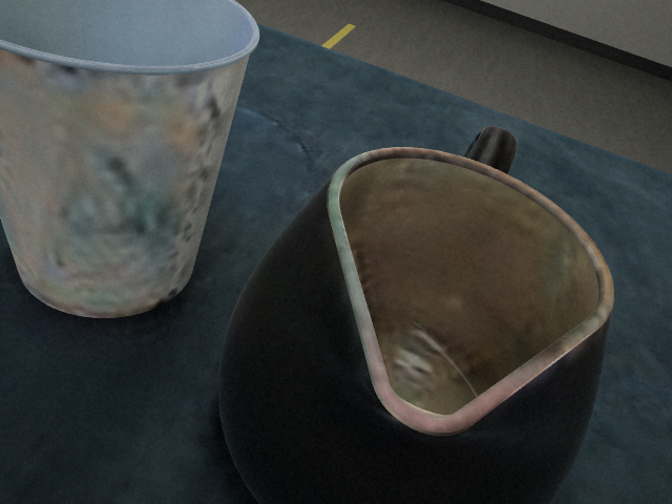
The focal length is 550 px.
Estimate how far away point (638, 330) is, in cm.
22.1
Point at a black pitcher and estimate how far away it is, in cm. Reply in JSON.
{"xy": [453, 263], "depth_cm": 16.6}
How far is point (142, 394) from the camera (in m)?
0.144
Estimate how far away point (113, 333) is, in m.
0.156
